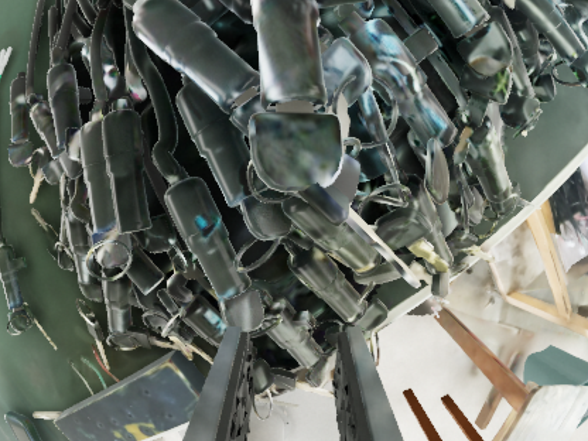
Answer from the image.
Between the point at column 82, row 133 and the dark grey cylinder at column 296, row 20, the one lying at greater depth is the point at column 82, row 133.
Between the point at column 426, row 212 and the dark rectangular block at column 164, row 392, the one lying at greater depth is the dark rectangular block at column 164, row 392.
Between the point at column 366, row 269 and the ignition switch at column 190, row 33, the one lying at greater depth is the point at column 366, row 269.
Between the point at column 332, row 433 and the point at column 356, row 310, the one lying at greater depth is the point at column 332, row 433.
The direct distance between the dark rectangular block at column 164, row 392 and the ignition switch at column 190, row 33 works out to 22 centimetres.
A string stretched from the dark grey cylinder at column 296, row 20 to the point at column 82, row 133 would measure 12 centimetres.
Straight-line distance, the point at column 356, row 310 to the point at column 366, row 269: 4 centimetres.
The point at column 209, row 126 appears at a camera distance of 11 centimetres.
